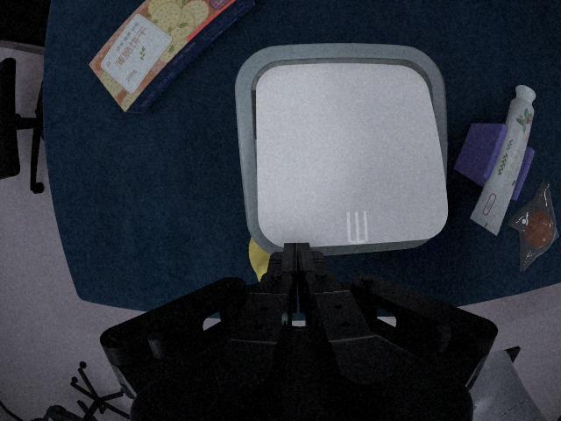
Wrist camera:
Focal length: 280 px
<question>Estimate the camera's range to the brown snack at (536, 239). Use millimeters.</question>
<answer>Roughly 323mm.</answer>
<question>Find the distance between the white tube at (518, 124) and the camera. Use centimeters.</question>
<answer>Maybe 23.9cm.</answer>
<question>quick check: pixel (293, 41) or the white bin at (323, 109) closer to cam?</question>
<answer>The white bin at (323, 109) is closer.</answer>
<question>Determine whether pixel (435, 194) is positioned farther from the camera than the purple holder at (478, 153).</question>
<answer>no</answer>
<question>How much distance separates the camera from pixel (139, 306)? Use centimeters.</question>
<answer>About 41.9cm.</answer>
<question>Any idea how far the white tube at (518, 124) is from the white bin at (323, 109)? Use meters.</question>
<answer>Best guess: 0.275m.</answer>
